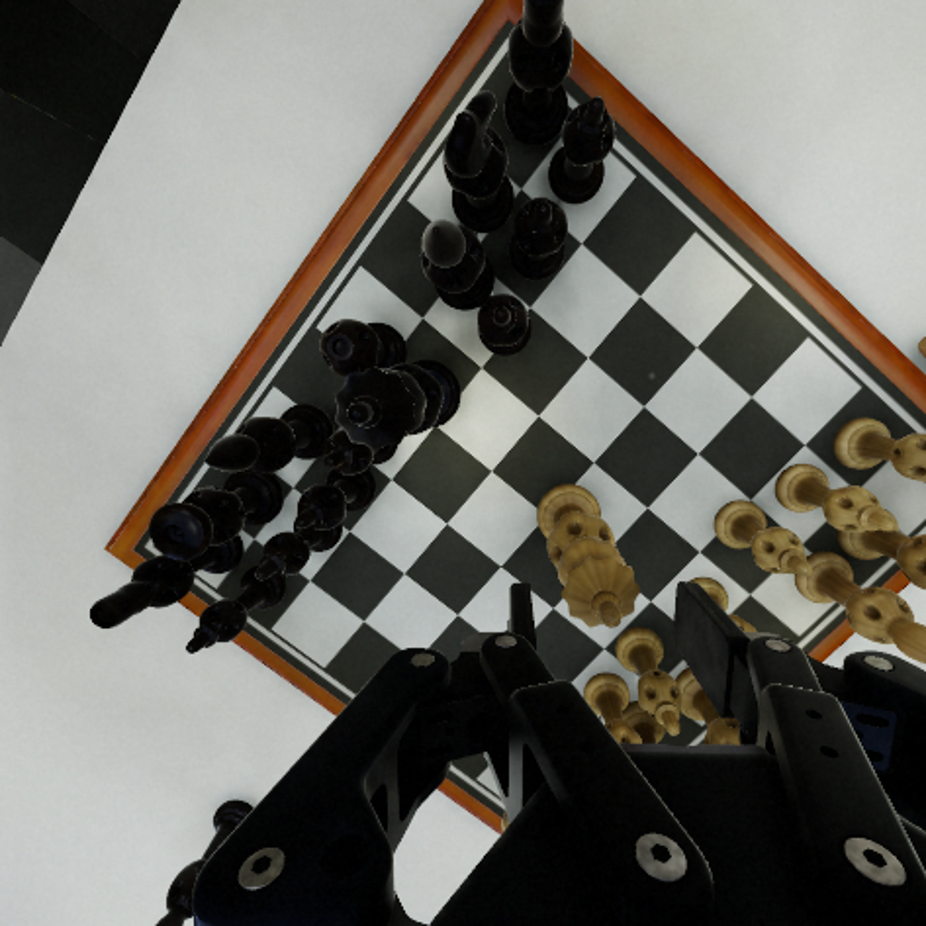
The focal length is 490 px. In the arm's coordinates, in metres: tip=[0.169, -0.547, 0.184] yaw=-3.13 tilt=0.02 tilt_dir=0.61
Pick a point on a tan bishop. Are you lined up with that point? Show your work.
Tan bishop: at (876, 619)
Going straight down, the gripper lands at: (565, 511)
Error right in the picture ≈ 0.137 m
Error up in the picture ≈ -0.035 m
Picture right, in the arm's axes = (cos(yaw), sin(yaw)) = (cos(-3.13), sin(-3.13)) = (-1.000, -0.012)
Picture up, in the arm's axes = (-sin(yaw), cos(yaw)) = (0.012, -1.000)
Move = error right · picture right + error up · picture up = 0.137 · (-1.000, -0.012) + (-0.035) · (0.012, -1.000) = (-0.137, 0.033) m
Goal = tip + move = (0.169, -0.547) + (-0.137, 0.033) = (0.032, -0.514) m
Distance to move = √((-0.137)² + 0.033²) = 0.141 m
Lined up (within 0.02 m)? 0.141 ≥ 0.02, so no
